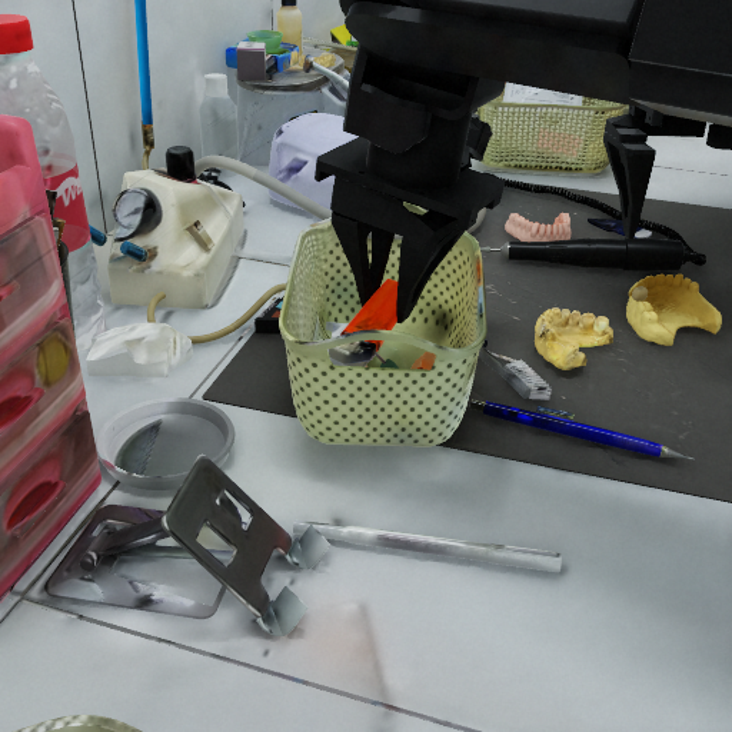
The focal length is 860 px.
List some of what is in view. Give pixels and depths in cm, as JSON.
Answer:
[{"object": "black rotary handpiece", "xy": [622, 250], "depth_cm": 75.1}, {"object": "light grey hose", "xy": [292, 193], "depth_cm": 72.6}, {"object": "metal stand", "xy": [195, 508], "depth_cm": 40.9}]

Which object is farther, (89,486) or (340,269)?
(340,269)

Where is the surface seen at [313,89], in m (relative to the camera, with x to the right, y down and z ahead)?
(-0.056, -0.298, 0.926)

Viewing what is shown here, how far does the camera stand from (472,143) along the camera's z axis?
57.8 centimetres

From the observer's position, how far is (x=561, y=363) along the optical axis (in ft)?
2.006

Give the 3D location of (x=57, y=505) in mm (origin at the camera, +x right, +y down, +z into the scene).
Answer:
(-163, 74, 455)

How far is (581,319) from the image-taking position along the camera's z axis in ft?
2.146

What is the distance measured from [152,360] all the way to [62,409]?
152 millimetres

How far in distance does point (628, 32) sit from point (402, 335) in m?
0.194

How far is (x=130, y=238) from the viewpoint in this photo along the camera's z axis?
0.678m

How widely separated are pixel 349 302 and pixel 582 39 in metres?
0.327

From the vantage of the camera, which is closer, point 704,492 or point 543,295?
point 704,492

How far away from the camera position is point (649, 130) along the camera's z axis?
25.20 inches

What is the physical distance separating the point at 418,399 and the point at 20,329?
21.8cm

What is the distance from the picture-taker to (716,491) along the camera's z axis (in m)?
0.514

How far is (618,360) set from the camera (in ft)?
2.088

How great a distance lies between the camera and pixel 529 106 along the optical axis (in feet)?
3.051

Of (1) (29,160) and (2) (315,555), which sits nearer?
(1) (29,160)
